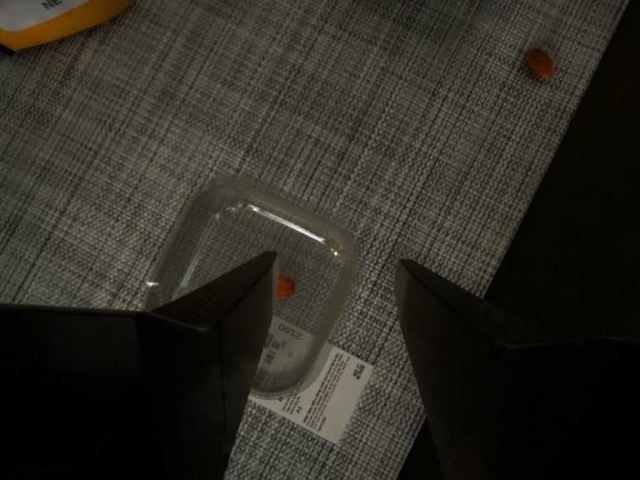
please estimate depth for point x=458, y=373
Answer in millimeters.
The depth is 71mm.
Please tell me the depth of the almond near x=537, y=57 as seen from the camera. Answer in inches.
Its depth is about 7.6in.
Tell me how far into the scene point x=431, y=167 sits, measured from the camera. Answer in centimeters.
The depth is 19.4cm.
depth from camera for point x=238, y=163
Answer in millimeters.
196mm, roughly.
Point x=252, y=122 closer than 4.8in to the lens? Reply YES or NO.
NO
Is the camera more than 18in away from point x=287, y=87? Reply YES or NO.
NO
